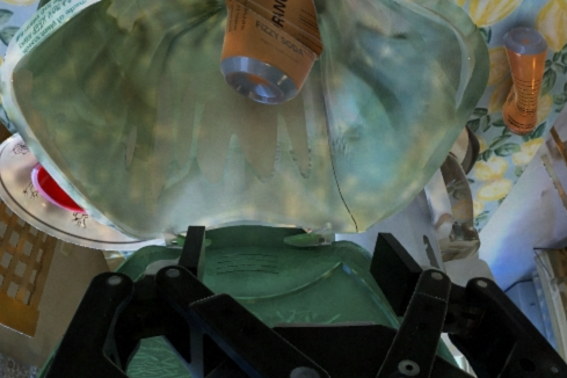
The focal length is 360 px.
[request] Which way should I jog the tool to line it up with the pale green bin at <75, 77>, left or right?
[reply] Left.
[request] Give me the side offset to the orange can at <518, 44>, measured from the fingertips. A rough figure will do.
[reply] Right 0.29 m.
[request] What is the two-direction offset between the gripper axis and the spot at <400, 85>? A rough figure will do.
[reply] Right 0.08 m and up 0.07 m.
[request] camera to the orange can at <518, 44> distance pls
A rough figure will do.
[reply] 0.31 m.
[request] Vertical misalignment, gripper frame, to the orange can at <518, 44>: how much and which way? A rough figure will do.
[reply] Up 0.14 m.
